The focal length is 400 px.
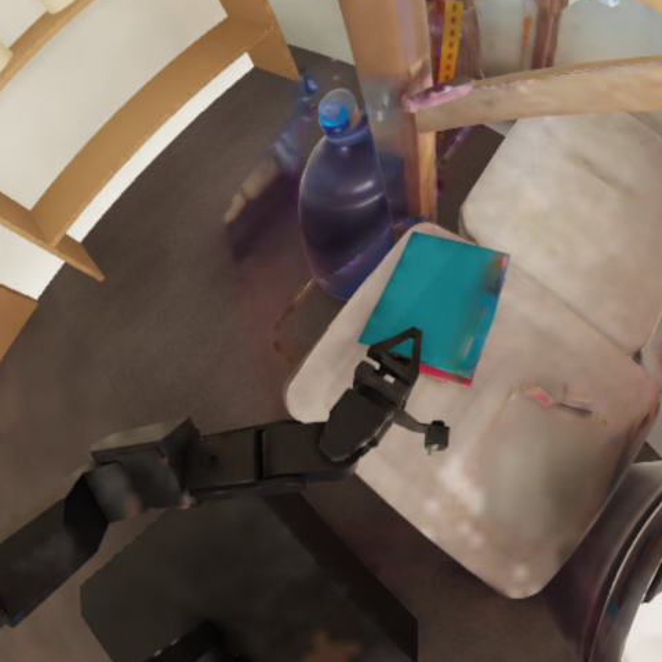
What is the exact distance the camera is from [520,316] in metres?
0.585

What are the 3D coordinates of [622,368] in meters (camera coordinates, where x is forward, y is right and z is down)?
(0.524, 0.471, 0.058)

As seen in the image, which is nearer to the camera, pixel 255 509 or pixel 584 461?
pixel 584 461

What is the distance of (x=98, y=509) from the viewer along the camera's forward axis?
0.439 meters

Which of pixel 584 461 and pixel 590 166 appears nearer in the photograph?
pixel 584 461

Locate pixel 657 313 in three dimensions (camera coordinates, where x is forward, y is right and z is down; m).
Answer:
(0.537, 0.571, -0.030)

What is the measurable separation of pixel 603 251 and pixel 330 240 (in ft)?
1.678

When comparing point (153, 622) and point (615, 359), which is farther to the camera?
point (153, 622)

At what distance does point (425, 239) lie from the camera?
0.602 meters

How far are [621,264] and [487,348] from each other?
305 mm

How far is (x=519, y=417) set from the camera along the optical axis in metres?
0.548

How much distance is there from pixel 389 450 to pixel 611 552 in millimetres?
373

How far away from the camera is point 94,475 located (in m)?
0.445

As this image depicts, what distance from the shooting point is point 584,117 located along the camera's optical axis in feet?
2.141

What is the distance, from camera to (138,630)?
626 mm

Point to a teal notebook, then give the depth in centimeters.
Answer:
(455, 301), 55.6 centimeters

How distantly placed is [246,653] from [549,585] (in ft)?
1.925

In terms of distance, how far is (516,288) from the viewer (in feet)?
1.948
